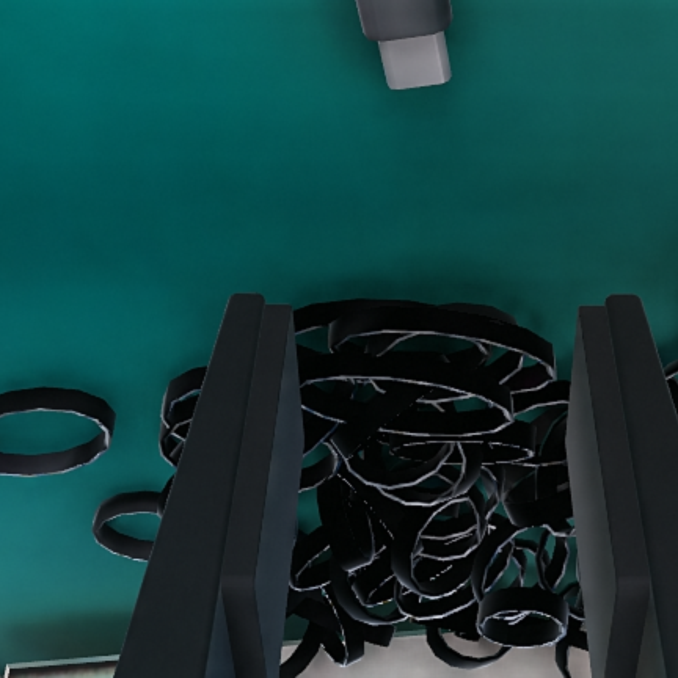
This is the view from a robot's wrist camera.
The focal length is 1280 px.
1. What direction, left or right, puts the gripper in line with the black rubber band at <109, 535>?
Left
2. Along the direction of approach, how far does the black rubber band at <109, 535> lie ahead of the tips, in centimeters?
About 5.3 cm
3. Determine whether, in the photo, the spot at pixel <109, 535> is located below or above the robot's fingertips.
Below
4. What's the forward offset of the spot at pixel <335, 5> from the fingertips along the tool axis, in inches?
About 0.9 in
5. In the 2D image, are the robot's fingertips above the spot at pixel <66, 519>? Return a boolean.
True
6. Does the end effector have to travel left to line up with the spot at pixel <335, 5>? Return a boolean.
True
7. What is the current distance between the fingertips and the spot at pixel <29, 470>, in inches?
About 4.1 in
